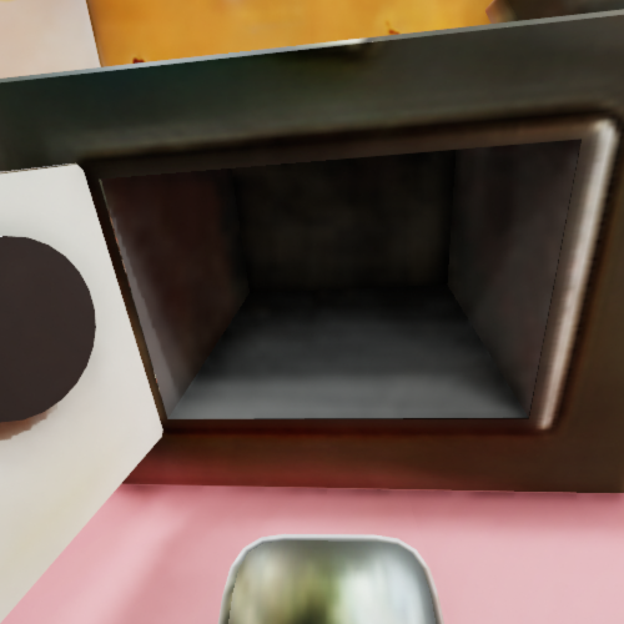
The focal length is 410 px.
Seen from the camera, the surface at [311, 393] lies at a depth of 0.17 m.
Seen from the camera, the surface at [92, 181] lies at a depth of 0.13 m.
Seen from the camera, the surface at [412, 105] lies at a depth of 0.11 m.
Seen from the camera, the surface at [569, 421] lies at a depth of 0.15 m.
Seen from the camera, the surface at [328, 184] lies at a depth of 0.26 m.
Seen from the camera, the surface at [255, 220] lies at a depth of 0.27 m.
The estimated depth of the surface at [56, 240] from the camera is 0.11 m.
